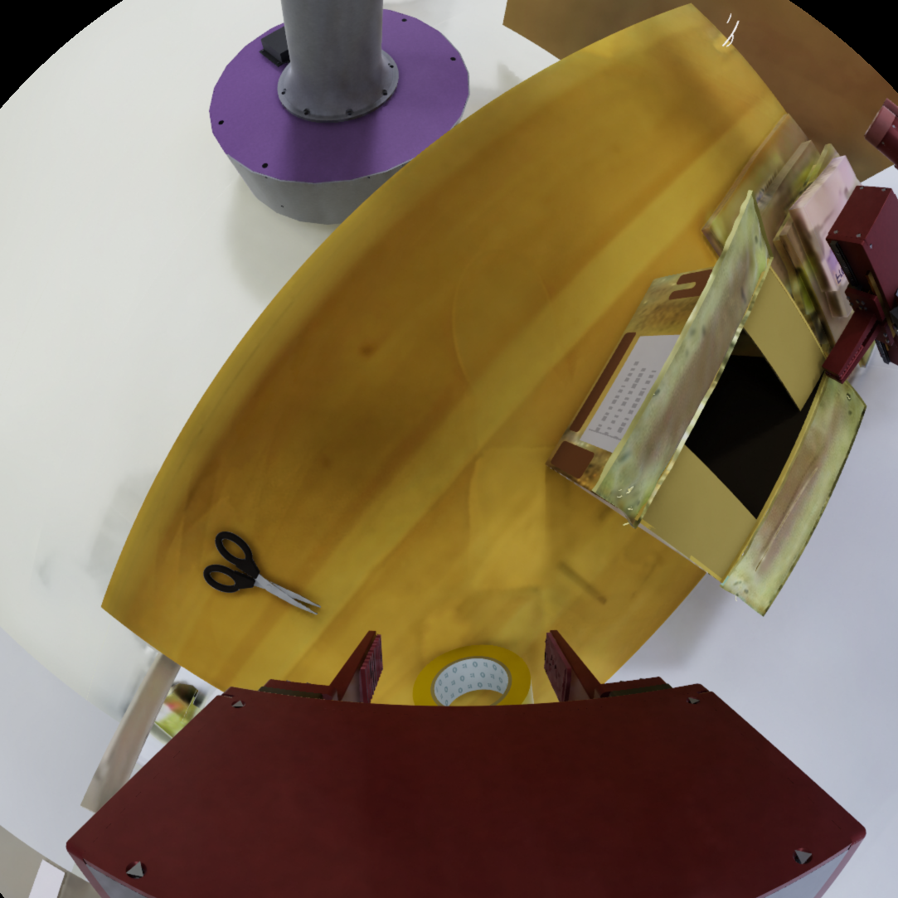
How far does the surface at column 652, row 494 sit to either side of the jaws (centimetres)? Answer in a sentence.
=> Seen from the wrist camera, the surface at column 652, row 494 is offset from the fingertips by 12.5 cm to the right.
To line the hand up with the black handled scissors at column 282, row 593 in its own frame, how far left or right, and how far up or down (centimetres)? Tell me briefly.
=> Go 17.6 cm to the left and 2.5 cm down.
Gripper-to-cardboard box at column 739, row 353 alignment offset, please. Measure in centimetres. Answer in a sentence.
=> To center the cardboard box at column 739, row 353 on the tool axis, the gripper moves 31.5 cm to the right and 23.2 cm up.
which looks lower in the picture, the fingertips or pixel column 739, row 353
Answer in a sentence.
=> In the picture, the fingertips appear lower than pixel column 739, row 353.
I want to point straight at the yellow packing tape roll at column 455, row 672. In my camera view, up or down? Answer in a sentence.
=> To face the yellow packing tape roll at column 455, row 672 head-on, the arm should shift in its camera frame down.
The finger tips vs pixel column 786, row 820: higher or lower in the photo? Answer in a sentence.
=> The finger tips are higher in the photo.
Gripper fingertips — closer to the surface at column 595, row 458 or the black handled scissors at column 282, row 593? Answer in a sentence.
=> Comparing distances from the fingertips to the surface at column 595, row 458 and to the black handled scissors at column 282, row 593, the shorter one belongs to the surface at column 595, row 458.
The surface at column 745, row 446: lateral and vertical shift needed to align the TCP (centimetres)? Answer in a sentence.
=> Lining the jaws up with the surface at column 745, row 446 requires a translation of 27.4 cm to the right and 12.2 cm up.
